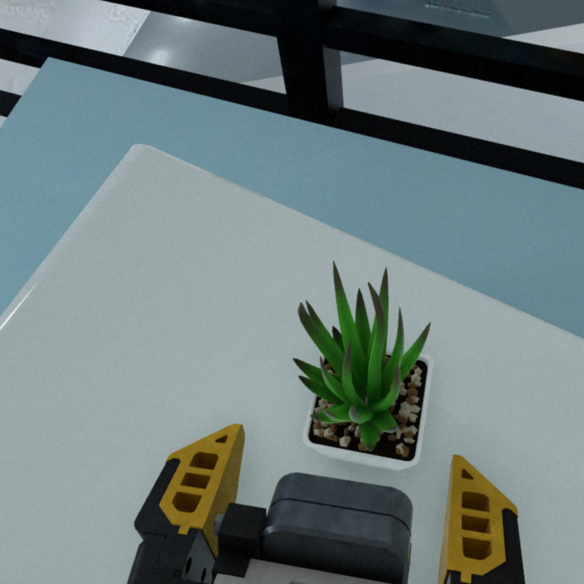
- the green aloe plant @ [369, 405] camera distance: 31.1 centimetres
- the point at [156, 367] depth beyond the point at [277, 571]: 18.4 centimetres
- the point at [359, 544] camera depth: 19.5 centimetres
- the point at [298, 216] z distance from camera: 41.4 centimetres
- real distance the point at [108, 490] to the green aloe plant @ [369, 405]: 14.2 centimetres
